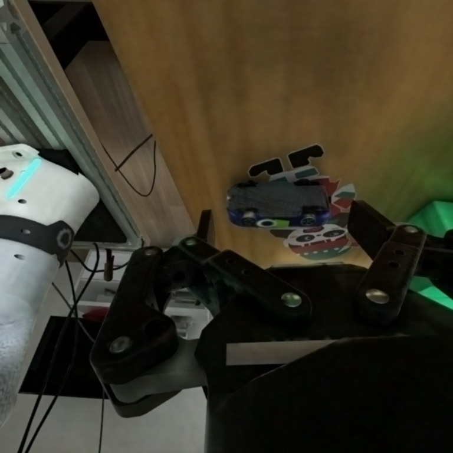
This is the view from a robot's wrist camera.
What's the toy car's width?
0.033 meters
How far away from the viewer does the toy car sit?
0.163 meters
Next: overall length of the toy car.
0.066 meters
